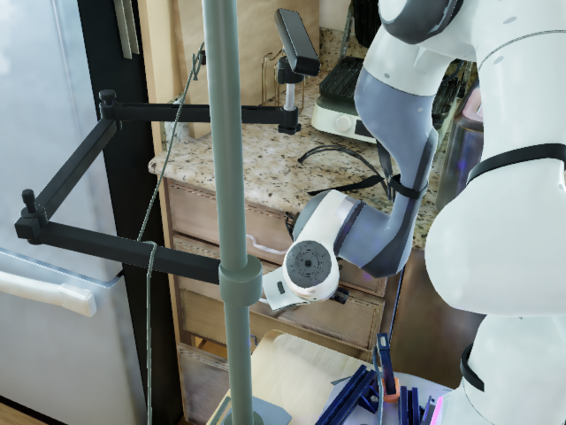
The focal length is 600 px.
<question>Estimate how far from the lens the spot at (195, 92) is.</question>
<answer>1.235 m</answer>
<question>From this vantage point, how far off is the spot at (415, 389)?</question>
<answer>0.839 m</answer>
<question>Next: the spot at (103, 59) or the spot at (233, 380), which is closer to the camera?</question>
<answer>the spot at (233, 380)</answer>
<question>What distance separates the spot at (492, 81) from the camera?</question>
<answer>0.570 m</answer>
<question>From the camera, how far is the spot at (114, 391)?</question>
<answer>1.477 m</answer>
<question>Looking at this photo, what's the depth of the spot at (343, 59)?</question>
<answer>1.435 m</answer>
